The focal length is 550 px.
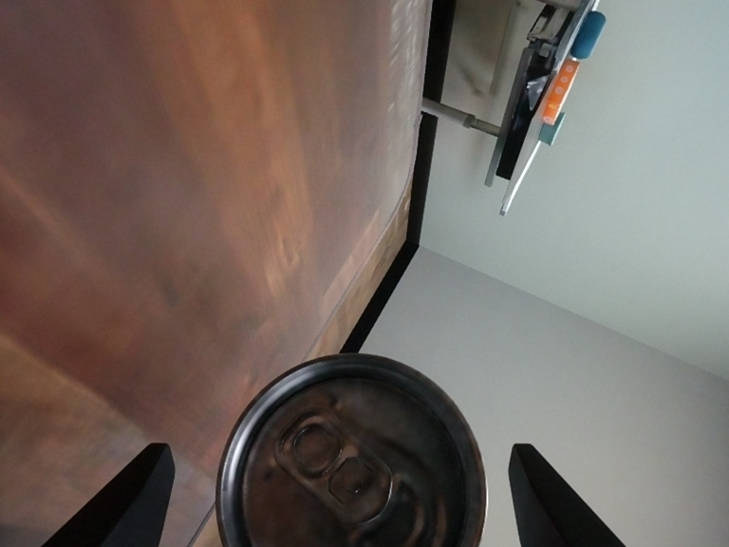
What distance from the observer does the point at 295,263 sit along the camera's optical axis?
34.9 centimetres

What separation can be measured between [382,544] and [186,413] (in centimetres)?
21.9

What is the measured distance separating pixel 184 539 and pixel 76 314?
0.258 m

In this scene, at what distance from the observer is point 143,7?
15.6 cm

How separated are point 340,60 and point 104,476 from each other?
0.229 meters

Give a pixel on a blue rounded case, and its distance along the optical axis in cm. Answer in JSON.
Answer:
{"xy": [586, 34], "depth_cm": 164.4}

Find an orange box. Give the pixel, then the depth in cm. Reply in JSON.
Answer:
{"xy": [562, 85], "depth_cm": 169.0}

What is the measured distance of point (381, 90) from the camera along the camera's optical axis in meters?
0.357

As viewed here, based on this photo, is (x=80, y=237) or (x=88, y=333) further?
(x=88, y=333)

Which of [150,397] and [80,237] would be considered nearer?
[80,237]

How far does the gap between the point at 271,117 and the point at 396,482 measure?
185 millimetres

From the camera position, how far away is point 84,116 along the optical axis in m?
0.154

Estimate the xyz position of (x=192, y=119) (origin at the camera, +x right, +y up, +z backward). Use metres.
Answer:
(-0.062, 0.055, -0.197)

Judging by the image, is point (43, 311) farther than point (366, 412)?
Yes

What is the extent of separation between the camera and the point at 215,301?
0.272 meters

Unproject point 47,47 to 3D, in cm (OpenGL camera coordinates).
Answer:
(-7.8, 5.6, -13.5)

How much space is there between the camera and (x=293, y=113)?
0.864 feet

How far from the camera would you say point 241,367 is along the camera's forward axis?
0.340 meters

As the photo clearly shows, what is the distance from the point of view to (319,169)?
32.0cm
